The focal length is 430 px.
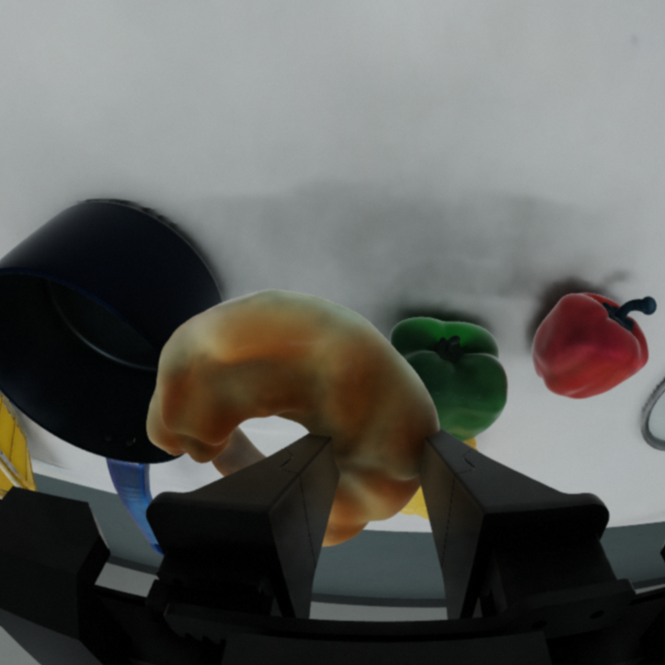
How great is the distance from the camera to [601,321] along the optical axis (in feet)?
0.672

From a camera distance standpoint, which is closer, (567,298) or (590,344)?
(590,344)

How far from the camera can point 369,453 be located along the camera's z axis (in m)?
0.125

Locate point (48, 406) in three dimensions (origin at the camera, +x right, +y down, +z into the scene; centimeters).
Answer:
(-22.0, 5.2, 28.3)

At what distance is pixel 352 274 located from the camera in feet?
0.861

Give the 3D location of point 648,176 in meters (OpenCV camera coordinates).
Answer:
(0.174, -0.092, 0.187)

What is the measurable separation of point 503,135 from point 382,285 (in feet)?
0.380

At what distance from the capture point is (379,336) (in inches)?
4.84

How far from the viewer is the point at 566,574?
64mm

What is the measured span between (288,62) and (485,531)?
0.677 ft

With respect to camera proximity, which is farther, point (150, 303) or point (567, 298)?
point (567, 298)

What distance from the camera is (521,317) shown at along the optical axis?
26.8 cm

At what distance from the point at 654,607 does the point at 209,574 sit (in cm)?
10.0

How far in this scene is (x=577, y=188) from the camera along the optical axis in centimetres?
20.2

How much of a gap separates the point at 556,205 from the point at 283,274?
167 mm

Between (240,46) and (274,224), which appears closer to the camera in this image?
(240,46)

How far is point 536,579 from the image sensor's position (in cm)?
6.5
